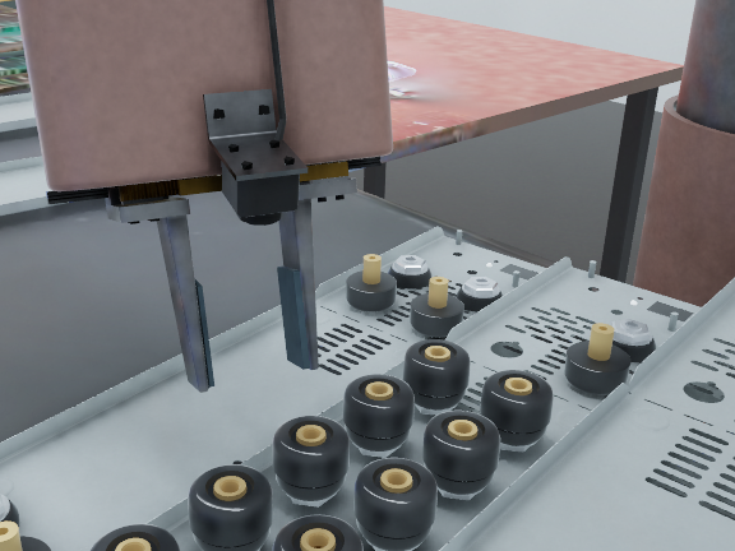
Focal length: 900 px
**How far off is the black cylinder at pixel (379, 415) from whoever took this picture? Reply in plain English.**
In this image, the depth of the black cylinder at pixel (379, 415) is roughly 387 millimetres.

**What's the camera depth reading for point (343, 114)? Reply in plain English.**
Along the camera's viewing axis, point (343, 114) is 367 millimetres out.

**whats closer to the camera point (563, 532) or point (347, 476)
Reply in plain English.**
In the depth comparison of point (563, 532) and point (347, 476), the closer one is point (563, 532).

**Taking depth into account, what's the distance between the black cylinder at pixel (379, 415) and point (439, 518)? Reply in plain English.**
The vector from the black cylinder at pixel (379, 415) to point (439, 518) has a length of 49 millimetres.

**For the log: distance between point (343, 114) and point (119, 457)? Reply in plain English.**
The distance separating point (343, 114) and point (119, 457) is roughly 194 millimetres.

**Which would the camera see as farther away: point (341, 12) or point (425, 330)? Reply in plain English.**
Between point (425, 330) and point (341, 12), the one that lies farther from the camera is point (425, 330).

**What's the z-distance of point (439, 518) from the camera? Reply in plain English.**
From where the picture was taken, point (439, 518) is about 372 millimetres away.

